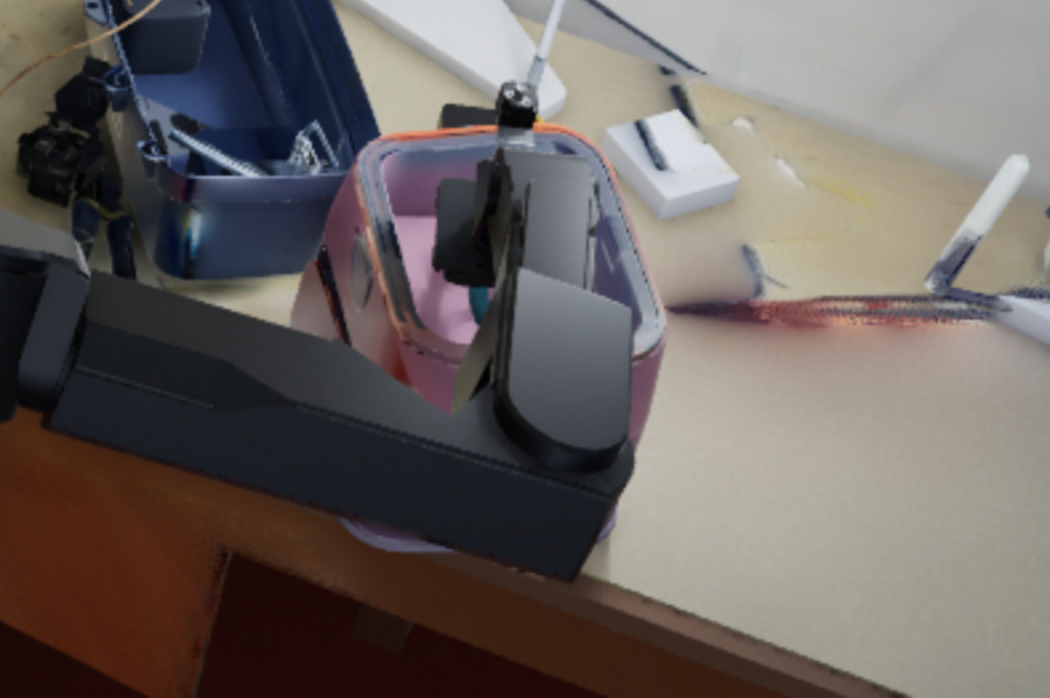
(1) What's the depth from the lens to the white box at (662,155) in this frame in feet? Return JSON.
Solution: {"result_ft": 9.6}
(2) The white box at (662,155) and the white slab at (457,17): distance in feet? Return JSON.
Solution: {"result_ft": 0.7}
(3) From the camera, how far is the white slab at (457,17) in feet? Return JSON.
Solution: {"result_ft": 9.9}
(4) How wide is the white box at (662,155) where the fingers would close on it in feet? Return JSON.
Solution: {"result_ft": 0.3}
